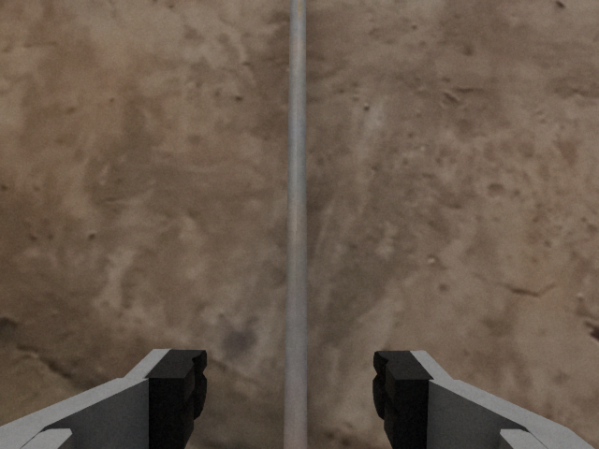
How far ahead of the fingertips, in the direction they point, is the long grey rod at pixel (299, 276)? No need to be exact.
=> ~6 cm
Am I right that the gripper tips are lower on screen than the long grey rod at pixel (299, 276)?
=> yes
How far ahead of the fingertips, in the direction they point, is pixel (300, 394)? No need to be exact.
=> ~5 cm
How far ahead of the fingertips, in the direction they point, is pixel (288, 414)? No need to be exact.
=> ~4 cm
